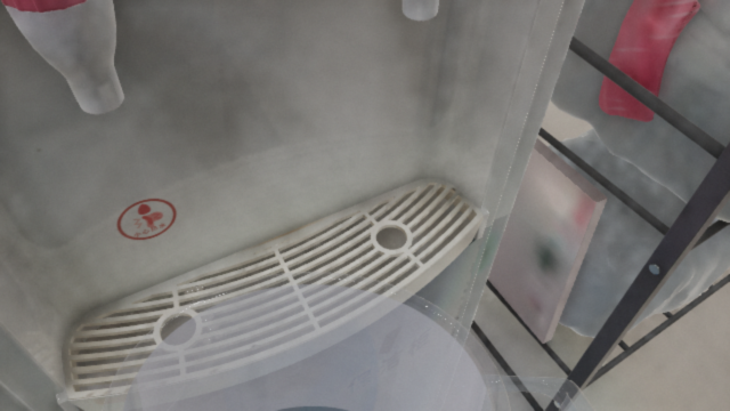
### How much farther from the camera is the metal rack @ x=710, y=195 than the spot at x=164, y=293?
122mm behind.

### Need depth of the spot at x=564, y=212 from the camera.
About 625mm.

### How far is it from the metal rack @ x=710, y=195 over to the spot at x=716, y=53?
Estimated: 103mm.

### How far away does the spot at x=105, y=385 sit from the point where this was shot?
About 272mm.

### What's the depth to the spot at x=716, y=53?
I'd say 417mm.

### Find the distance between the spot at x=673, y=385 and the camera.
That's 872mm.

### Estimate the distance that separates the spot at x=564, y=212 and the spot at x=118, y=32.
Roughly 529mm.

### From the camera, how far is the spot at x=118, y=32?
Estimated at 193mm.

